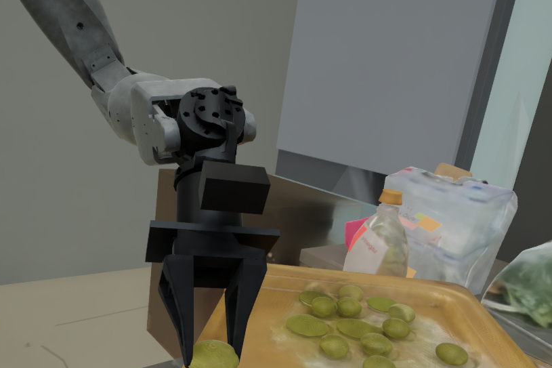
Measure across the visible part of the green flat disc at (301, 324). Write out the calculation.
Real size ≈ 5.3 cm
Opposite edges: (285, 321), (328, 329)
Size in the image = √((328 - 285)² + (329 - 321)²) = 44 px
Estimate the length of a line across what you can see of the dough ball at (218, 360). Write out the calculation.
Real size ≈ 3.3 cm
Opposite edges: (193, 355), (238, 365)
Size in the image = √((238 - 193)² + (365 - 355)²) = 46 px
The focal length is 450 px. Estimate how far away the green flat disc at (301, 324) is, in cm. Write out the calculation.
Depth = focal length × real size / size in the image = 450 × 5.3 / 44 = 54.2 cm
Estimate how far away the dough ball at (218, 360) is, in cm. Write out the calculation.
Depth = focal length × real size / size in the image = 450 × 3.3 / 46 = 32.3 cm
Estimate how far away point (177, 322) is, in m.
0.345
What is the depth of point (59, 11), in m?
0.698
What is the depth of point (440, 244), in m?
1.004
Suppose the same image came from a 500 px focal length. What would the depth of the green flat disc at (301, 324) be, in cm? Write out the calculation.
Depth = focal length × real size / size in the image = 500 × 5.3 / 44 = 60.2 cm
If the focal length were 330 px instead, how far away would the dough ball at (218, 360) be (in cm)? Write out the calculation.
Depth = focal length × real size / size in the image = 330 × 3.3 / 46 = 23.7 cm
